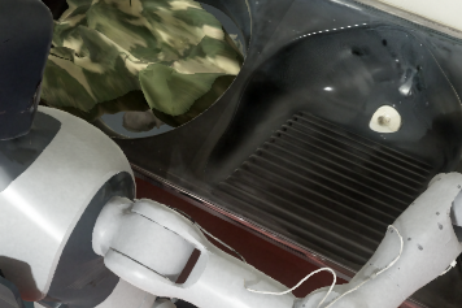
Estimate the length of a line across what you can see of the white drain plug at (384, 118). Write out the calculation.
True size ≈ 6.3 cm
Opposite edges: (373, 115), (402, 125)
Size in pixels = √((402 - 373)² + (125 - 115)²) = 31 px
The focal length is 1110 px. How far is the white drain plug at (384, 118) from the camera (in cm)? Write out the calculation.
Distance from the camera = focal length · true size / size in pixels = 1110 · 6.3 / 31 = 225.6 cm
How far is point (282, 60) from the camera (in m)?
2.199
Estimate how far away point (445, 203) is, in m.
1.738
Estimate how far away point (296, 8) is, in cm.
219.8
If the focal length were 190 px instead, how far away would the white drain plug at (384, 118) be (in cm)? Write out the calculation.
Distance from the camera = focal length · true size / size in pixels = 190 · 6.3 / 31 = 38.6 cm
